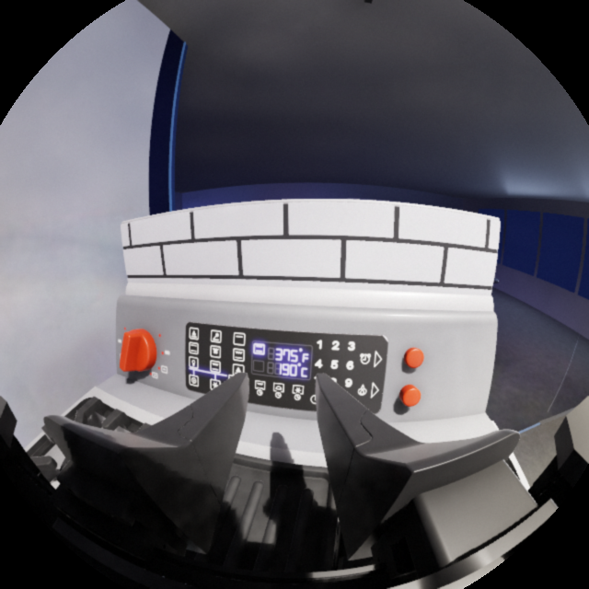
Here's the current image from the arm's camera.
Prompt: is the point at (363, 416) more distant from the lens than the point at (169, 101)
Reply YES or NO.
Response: NO

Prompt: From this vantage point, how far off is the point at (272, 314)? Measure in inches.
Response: 6.7 inches

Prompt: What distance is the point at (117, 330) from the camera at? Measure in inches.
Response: 7.7 inches

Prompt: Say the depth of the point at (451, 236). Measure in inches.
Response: 5.6 inches

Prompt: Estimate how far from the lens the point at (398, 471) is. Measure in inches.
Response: 1.0 inches

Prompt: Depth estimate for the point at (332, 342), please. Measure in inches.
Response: 6.3 inches

